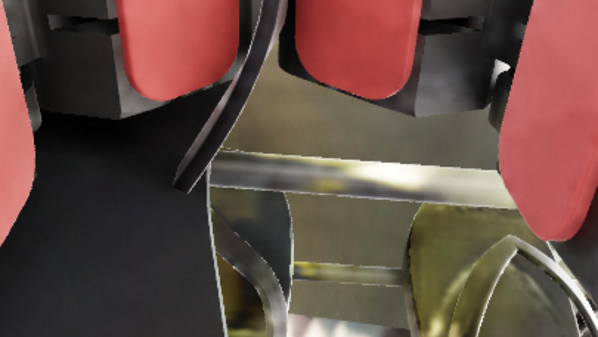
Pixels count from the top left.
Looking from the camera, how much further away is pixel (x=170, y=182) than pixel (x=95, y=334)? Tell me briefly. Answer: With pixel (x=95, y=334) set to zero depth, pixel (x=170, y=182) sits at 30 millimetres.
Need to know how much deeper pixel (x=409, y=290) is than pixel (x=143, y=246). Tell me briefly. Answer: Subtracting the depth of pixel (x=143, y=246) from that of pixel (x=409, y=290) gives 225 millimetres.
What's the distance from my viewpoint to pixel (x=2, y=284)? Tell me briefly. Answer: From the lens, pixel (x=2, y=284) is about 100 millimetres away.
